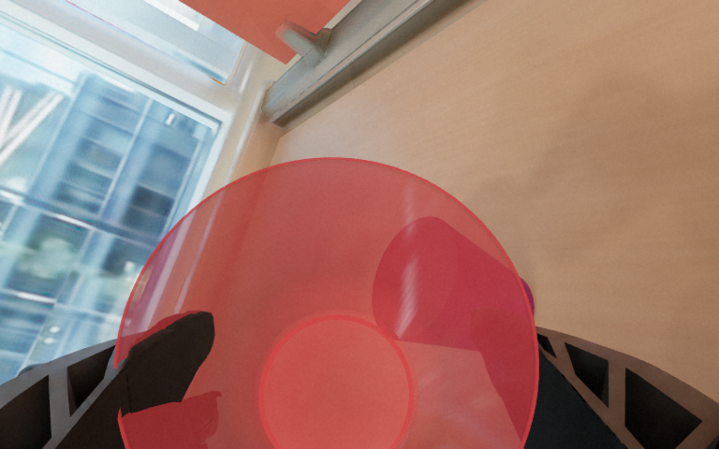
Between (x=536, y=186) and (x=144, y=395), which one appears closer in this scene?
(x=144, y=395)

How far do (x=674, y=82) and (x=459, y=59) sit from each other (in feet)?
0.80

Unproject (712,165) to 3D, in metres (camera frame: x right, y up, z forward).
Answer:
(0.183, 0.031, 0.236)

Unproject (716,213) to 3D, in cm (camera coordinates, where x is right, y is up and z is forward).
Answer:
(17.7, 0.5, 22.6)

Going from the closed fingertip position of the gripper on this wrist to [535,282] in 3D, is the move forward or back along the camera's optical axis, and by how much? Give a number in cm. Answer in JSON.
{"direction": "forward", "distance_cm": 17.8}

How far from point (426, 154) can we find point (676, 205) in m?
0.25

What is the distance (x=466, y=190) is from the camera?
39.3cm

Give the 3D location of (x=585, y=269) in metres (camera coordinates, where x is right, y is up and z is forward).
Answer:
(0.136, -0.027, 0.274)

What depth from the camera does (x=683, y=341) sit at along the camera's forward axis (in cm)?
21.8

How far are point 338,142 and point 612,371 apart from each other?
24.61 inches

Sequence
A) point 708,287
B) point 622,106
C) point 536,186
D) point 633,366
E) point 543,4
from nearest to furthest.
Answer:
point 633,366, point 708,287, point 622,106, point 536,186, point 543,4

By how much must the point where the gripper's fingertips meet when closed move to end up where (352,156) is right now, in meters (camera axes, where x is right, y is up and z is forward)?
(-0.003, 0.123, 0.498)

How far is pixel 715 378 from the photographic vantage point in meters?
0.20

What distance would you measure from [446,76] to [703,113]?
0.914ft

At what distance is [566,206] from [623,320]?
0.281 ft

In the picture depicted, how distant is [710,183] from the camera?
234 mm

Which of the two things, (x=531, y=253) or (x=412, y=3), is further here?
(x=412, y=3)

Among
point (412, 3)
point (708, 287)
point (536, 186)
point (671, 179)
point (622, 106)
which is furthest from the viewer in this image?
point (412, 3)

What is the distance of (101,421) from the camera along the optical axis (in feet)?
0.23

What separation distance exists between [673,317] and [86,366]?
0.25 m

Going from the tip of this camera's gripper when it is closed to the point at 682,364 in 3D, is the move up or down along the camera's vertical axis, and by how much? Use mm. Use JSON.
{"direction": "down", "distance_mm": 35}

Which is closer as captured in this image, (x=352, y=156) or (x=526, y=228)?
(x=526, y=228)

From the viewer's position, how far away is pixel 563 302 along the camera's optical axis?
0.28 meters

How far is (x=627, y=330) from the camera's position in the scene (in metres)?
0.24

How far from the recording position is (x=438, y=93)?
492 millimetres

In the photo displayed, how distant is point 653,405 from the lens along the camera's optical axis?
0.07 metres

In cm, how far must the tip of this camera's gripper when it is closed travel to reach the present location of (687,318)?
19.2
